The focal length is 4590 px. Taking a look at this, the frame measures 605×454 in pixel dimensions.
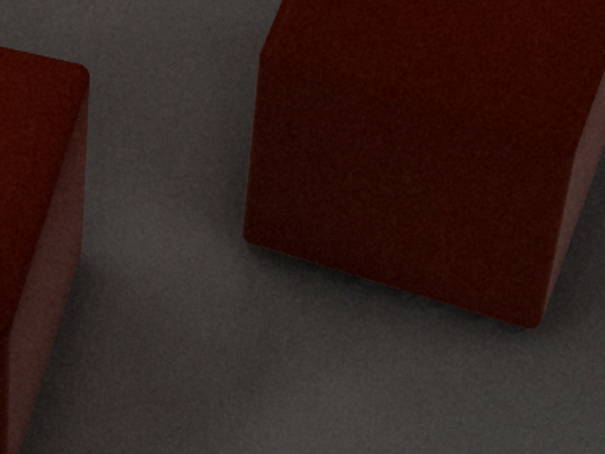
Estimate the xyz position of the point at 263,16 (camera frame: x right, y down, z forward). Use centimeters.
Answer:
(-0.6, -3.4, 75.2)

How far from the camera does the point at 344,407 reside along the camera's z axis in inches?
27.96

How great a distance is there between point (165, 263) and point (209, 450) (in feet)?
0.12

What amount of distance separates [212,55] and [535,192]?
7.9 centimetres

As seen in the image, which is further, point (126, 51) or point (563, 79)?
point (126, 51)

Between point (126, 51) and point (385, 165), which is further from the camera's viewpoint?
point (126, 51)

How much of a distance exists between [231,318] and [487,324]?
0.04 metres

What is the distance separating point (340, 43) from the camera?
27.05 inches

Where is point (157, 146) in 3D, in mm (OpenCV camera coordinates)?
(-23, -13, 736)

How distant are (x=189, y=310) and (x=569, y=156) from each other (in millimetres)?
73

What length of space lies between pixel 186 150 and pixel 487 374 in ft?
0.21

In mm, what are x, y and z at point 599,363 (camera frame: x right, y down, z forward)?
(46, 21, 718)

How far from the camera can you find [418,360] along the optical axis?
71.6cm

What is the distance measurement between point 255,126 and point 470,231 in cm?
3.7

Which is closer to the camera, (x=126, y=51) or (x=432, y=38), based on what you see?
(x=432, y=38)

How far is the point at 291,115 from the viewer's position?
694 millimetres

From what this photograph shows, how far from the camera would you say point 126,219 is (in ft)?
2.39

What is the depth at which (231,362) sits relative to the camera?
0.71 m

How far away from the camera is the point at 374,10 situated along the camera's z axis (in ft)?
2.27

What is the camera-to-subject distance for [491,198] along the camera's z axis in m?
0.69

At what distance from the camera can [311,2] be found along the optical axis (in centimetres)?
69.1
